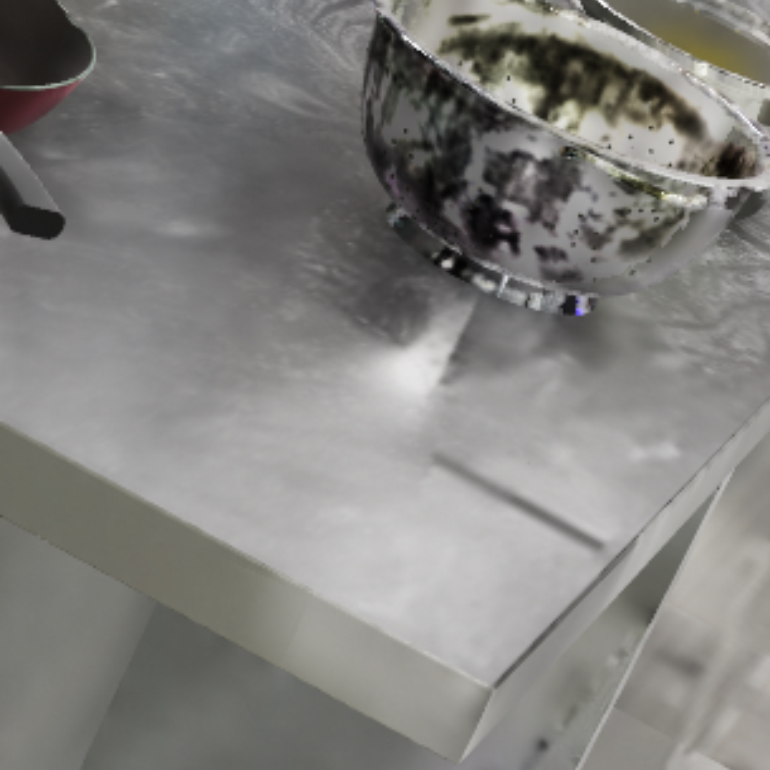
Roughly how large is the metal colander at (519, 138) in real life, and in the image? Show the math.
Physical size: about 20.5 cm
Opposite edges: (371, 35), (693, 258)
Size in the image = sqrt((693 - 371)^2 + (258 - 35)^2) = 392 px
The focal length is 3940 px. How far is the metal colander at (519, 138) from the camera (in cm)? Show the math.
Distance = focal length * physical size / size in the image = 3940 * 20.5 / 392 = 206.0 cm
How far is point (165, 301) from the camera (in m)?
1.859
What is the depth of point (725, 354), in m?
2.165
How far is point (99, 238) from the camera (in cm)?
189.4
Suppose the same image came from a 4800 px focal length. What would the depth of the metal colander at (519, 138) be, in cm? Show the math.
Distance = focal length * physical size / size in the image = 4800 * 20.5 / 392 = 251.0 cm
